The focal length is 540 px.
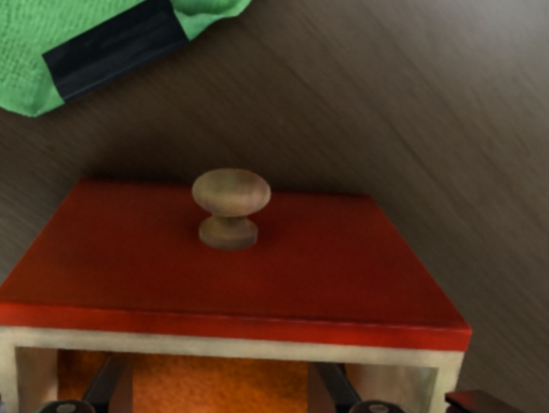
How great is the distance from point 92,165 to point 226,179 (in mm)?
74

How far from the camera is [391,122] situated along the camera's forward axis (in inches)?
8.10

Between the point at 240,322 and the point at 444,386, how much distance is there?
2.10 inches

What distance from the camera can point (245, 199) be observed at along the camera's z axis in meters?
0.149

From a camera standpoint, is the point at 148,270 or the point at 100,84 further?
the point at 100,84

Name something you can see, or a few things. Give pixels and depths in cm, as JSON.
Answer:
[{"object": "wooden box", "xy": [103, 275], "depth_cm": 13.5}]

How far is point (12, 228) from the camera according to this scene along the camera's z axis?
207 millimetres

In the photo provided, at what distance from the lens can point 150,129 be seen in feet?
0.646

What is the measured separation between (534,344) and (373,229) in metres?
0.120

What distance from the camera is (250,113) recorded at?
0.199 metres

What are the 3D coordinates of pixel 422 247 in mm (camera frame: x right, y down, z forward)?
(60, 17, 228)

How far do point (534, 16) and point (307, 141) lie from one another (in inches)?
3.44

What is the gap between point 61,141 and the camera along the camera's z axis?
0.195 metres

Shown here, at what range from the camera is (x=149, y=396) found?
0.543 ft

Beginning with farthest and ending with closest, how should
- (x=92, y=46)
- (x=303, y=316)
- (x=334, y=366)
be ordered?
(x=92, y=46)
(x=334, y=366)
(x=303, y=316)

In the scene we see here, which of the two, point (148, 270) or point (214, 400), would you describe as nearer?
point (148, 270)

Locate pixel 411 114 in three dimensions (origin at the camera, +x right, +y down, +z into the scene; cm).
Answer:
(5.0, -3.4, 20.5)

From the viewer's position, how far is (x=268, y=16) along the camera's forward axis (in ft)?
0.611
